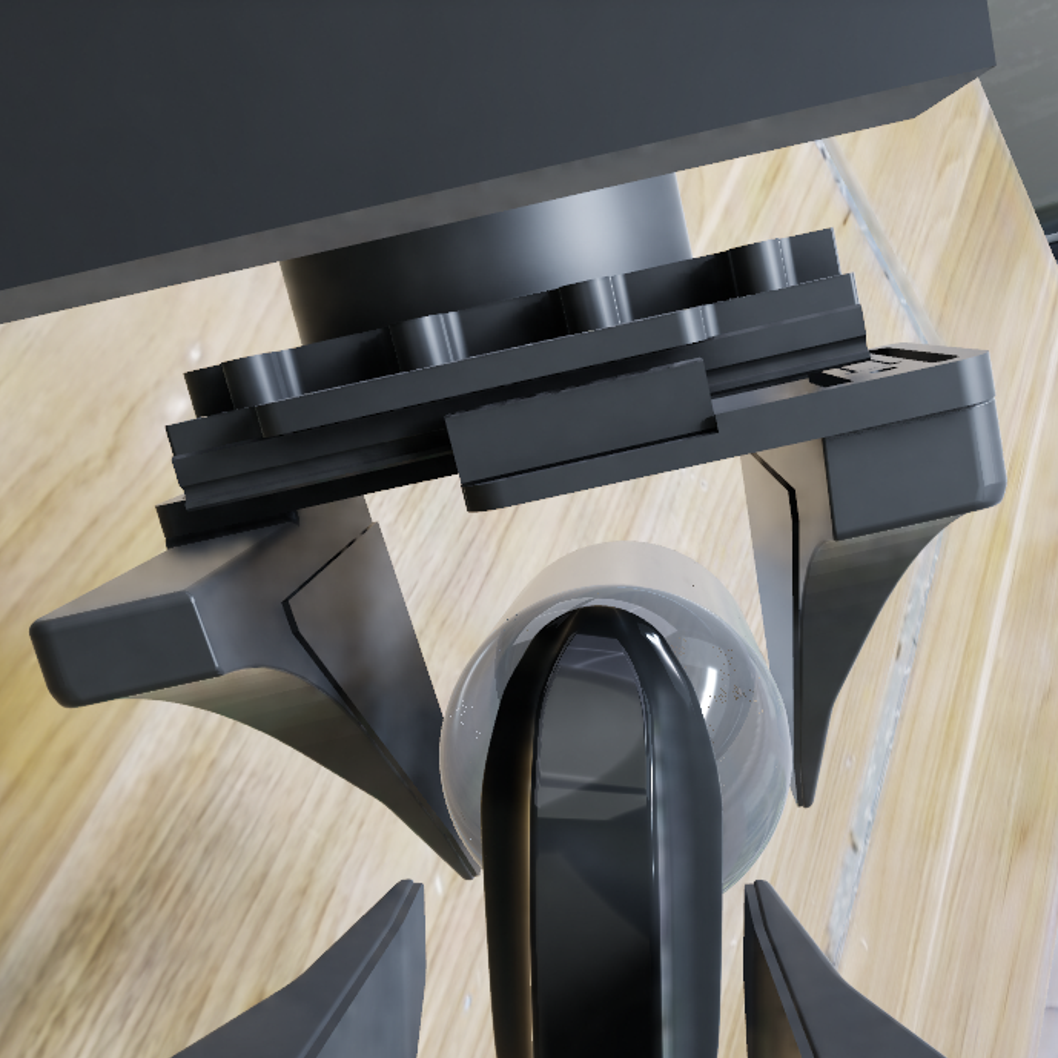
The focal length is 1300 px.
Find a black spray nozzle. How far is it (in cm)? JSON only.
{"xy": [582, 879], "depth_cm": 14.8}
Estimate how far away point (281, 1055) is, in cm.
10.7
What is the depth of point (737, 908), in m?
0.554
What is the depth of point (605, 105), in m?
0.090
